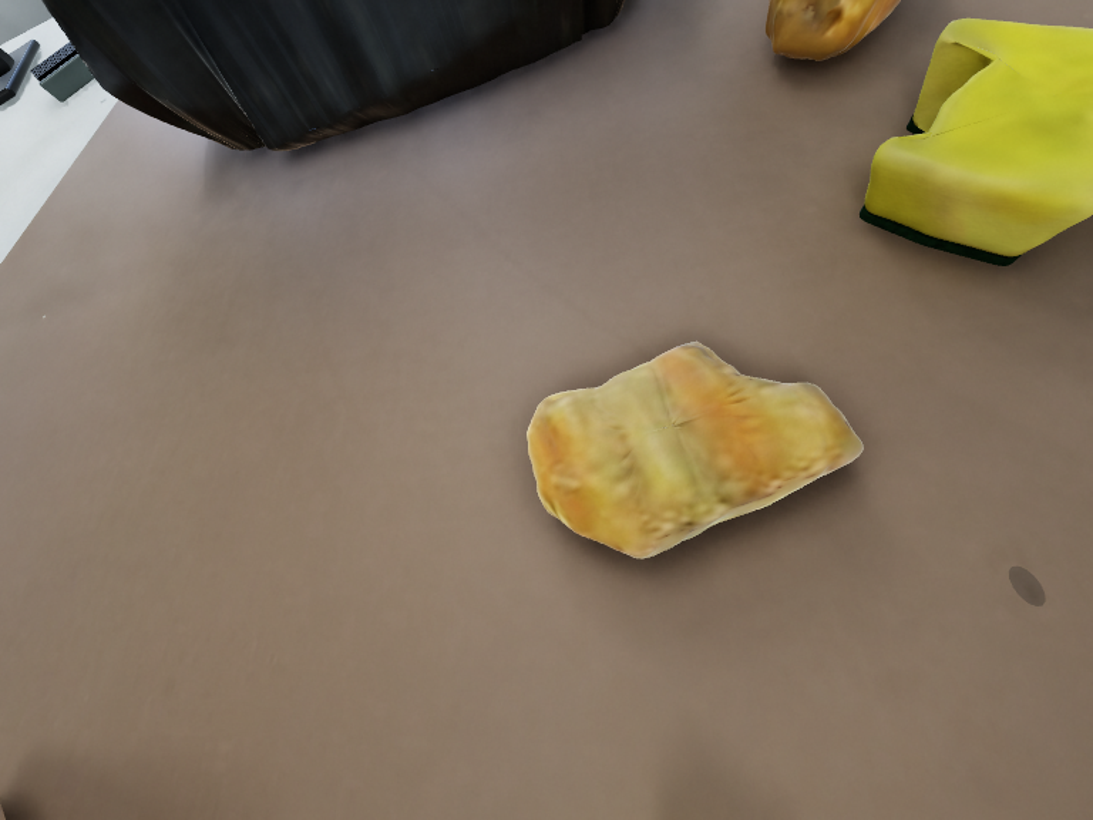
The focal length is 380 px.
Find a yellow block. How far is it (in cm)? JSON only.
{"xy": [1018, 100], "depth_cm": 11.2}
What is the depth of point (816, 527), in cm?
10.7
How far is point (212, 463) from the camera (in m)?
0.176
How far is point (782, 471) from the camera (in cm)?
9.5
